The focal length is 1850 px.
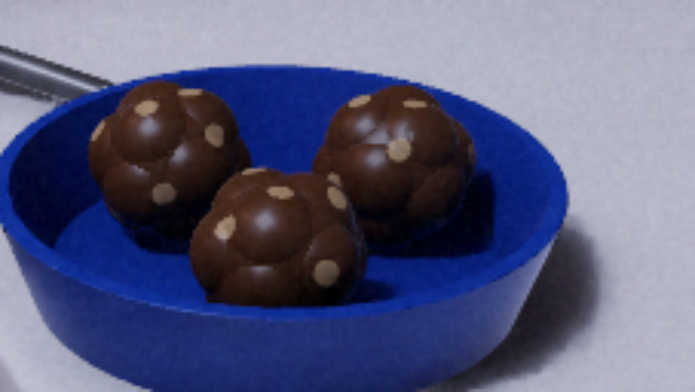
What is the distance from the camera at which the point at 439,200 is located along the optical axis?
34.4cm

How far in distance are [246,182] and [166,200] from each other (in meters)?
0.031

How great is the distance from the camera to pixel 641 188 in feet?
1.291

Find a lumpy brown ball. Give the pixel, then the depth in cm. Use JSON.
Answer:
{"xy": [399, 194], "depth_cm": 34.1}

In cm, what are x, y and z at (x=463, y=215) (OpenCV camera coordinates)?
(2.3, 0.4, 37.0)

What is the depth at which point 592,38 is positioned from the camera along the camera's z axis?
0.470 meters

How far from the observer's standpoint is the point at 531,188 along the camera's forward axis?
1.151 feet

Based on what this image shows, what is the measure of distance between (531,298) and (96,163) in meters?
0.085

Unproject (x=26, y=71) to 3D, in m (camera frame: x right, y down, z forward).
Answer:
(-0.073, -0.028, 0.419)

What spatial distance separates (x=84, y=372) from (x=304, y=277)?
44mm

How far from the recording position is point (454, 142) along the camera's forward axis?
0.346 meters

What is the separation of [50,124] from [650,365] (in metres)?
0.123

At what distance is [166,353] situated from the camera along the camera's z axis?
304 millimetres

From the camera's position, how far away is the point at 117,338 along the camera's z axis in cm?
30.8

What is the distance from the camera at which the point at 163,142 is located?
33.9cm
